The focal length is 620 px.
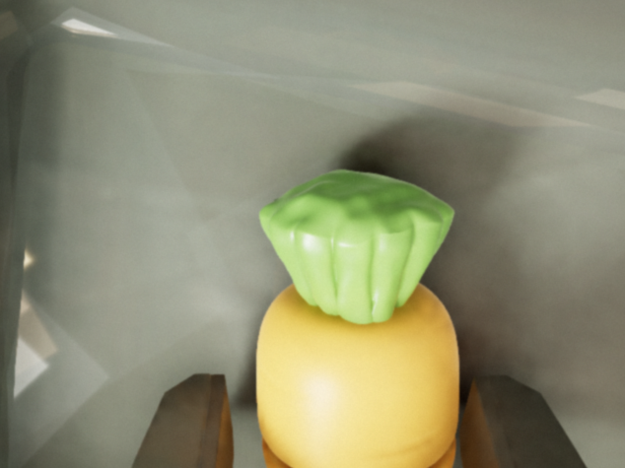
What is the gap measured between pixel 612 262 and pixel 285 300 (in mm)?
71

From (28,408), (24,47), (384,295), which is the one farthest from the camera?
(28,408)

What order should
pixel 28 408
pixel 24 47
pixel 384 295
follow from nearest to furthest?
pixel 384 295, pixel 24 47, pixel 28 408

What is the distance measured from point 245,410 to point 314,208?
0.209 feet

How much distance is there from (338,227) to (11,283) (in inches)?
3.15

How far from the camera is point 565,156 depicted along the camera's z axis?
12.3 centimetres

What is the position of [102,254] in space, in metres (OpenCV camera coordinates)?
(-0.044, 0.004, 0.130)

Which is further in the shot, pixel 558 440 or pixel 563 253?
pixel 563 253

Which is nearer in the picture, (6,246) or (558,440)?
(558,440)

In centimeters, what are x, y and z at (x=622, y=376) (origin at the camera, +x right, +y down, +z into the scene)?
(6.8, 3.1, 13.5)

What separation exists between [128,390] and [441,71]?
0.095m

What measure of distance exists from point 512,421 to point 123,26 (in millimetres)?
102

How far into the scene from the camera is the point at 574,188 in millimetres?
125

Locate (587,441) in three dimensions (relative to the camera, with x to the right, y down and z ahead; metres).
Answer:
(0.062, 0.047, 0.139)

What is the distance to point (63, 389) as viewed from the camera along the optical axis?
13.8cm

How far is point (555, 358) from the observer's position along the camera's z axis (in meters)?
0.134

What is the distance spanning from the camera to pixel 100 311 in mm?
133

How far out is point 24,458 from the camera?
5.62 inches

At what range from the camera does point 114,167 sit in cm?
12.5

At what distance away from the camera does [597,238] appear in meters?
0.127

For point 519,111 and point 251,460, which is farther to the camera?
point 251,460

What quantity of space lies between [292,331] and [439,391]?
0.085ft

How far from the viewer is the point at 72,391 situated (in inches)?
5.44
